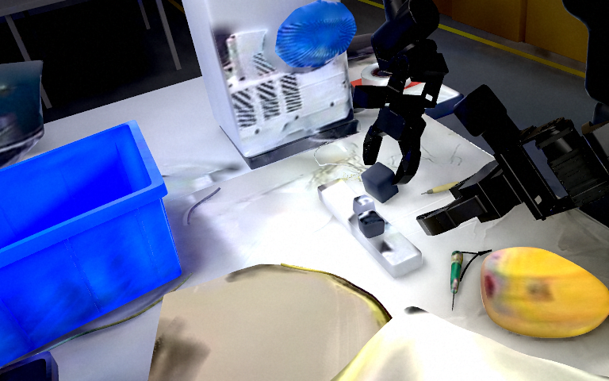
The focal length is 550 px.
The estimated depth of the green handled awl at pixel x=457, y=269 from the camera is 0.904 m.
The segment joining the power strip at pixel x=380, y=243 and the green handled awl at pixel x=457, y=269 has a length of 0.139 m.
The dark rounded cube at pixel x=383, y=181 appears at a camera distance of 1.080 m.
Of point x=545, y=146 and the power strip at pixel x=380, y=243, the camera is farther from the power strip at pixel x=380, y=243.
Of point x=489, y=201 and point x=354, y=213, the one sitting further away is point x=354, y=213.
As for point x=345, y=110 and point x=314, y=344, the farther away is point x=345, y=110.
